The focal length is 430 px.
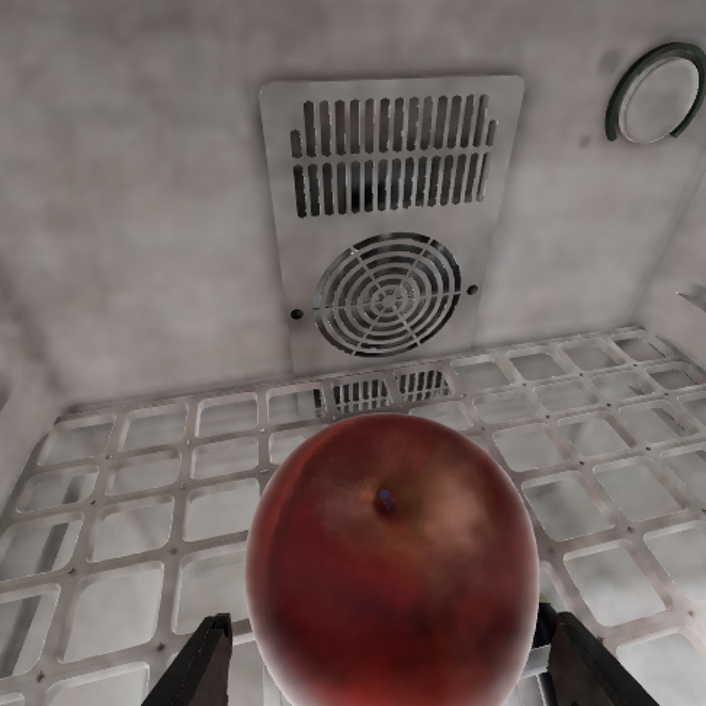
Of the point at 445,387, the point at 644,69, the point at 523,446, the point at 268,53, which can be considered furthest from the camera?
the point at 523,446

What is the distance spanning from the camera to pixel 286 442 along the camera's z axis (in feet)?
0.97

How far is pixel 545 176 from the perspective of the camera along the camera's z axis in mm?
197

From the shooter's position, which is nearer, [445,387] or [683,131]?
[683,131]

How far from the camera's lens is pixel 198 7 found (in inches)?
5.12

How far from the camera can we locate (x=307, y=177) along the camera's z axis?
0.561ft

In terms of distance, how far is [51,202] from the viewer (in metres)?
0.16

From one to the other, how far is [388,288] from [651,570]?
15.6 centimetres

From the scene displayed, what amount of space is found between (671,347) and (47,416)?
13.76 inches

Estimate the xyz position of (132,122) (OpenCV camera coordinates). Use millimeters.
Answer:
(-81, -86, 150)

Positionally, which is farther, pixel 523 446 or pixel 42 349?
pixel 523 446

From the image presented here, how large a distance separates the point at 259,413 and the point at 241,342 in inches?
1.51

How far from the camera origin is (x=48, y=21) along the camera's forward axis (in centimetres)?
12.6

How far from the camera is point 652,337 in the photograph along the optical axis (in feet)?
0.88

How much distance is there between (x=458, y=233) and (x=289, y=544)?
6.16 inches

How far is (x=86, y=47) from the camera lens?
0.434 feet

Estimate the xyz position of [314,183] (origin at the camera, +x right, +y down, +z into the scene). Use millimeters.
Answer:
(-16, -75, 177)
